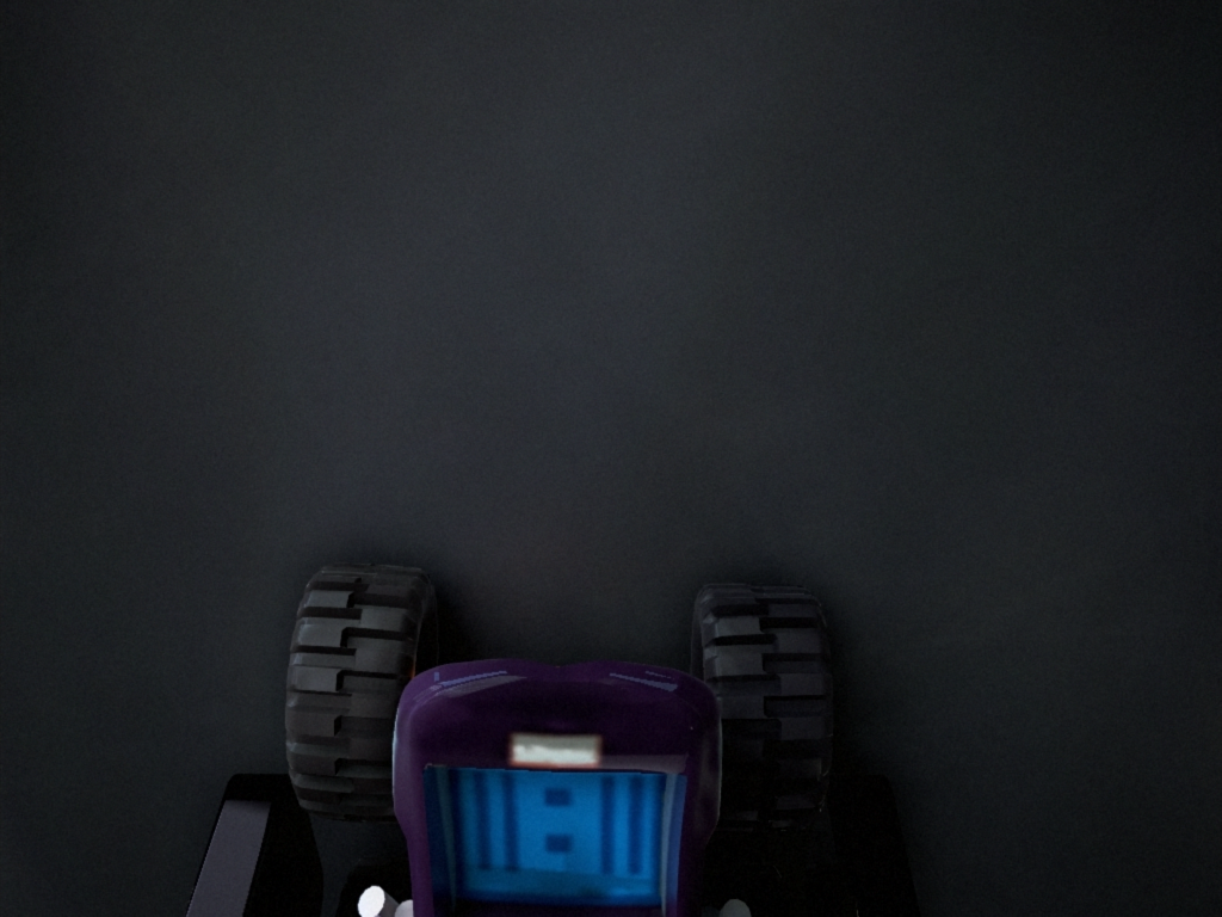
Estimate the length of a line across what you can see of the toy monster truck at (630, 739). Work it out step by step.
True size ≈ 5.1 cm
Endpoints: (286, 739), (831, 739)
Size in the image = 831 − 286 = 545 px
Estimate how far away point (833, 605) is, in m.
0.135
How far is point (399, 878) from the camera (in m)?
0.137
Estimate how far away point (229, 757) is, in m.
0.144
